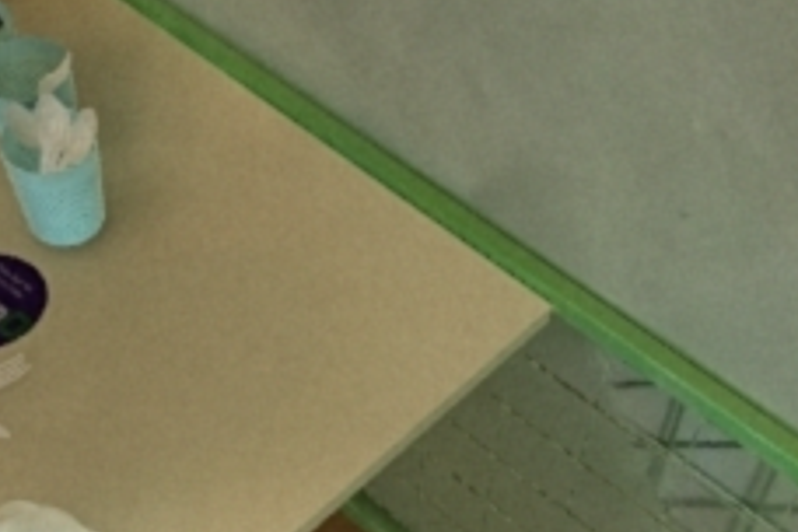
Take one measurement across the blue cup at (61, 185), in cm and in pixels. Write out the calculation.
Actual size: about 8.1 cm
Endpoints: (14, 185), (101, 185)
Size in pixels = 101 - 14 = 87 px
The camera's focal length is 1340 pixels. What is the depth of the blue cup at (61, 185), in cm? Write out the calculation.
Depth = focal length * actual size / size in pixels = 1340 * 8.1 / 87 = 124.8 cm
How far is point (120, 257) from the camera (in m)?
1.332
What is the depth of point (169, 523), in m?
1.160
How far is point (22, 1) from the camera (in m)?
1.548
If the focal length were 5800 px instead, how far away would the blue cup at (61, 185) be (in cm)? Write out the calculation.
Depth = focal length * actual size / size in pixels = 5800 * 8.1 / 87 = 540.0 cm
